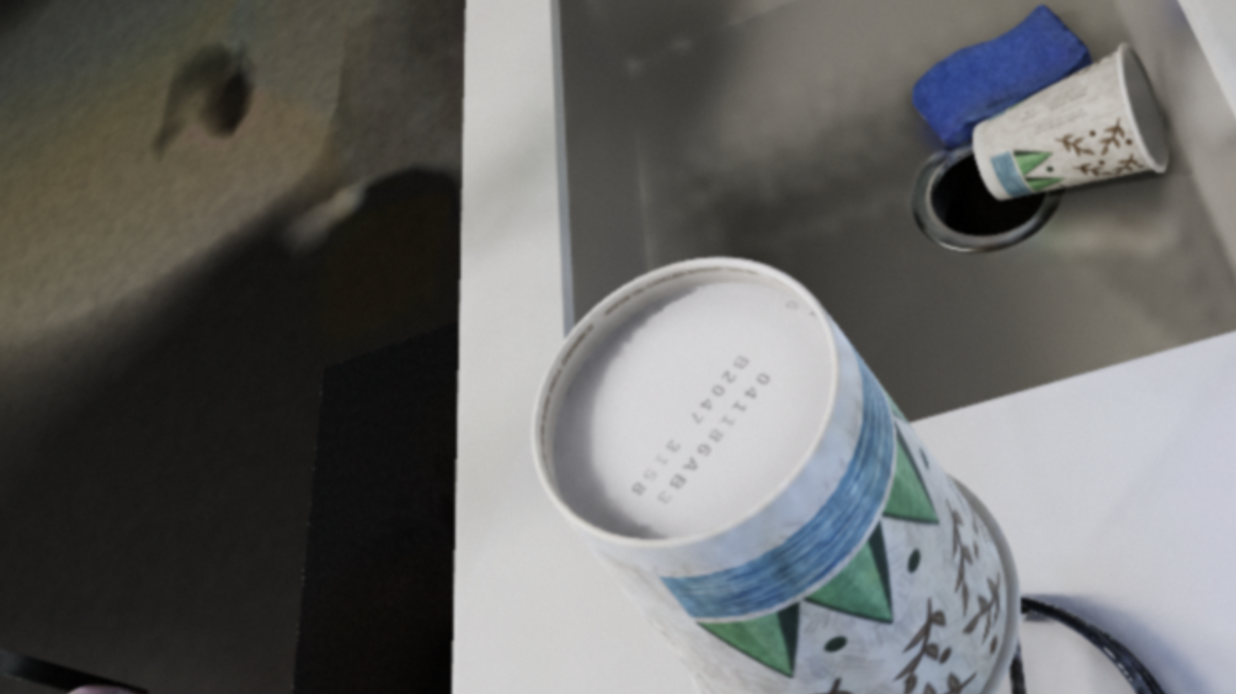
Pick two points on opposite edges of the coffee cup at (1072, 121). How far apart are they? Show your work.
Real size ≈ 13.3 cm
Edges: (973, 141), (1157, 104)
Size in pixels = √((1157 - 973)² + (141 - 104)²) = 188 px
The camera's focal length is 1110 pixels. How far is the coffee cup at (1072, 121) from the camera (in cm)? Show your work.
Distance = focal length × real size / size in pixels = 1110 × 13.3 / 188 = 78.5 cm
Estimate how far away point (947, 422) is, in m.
0.578
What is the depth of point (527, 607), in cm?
63.0
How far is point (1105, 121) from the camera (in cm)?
74.4
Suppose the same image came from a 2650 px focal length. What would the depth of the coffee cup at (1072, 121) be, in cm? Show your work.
Distance = focal length × real size / size in pixels = 2650 × 13.3 / 188 = 187.5 cm
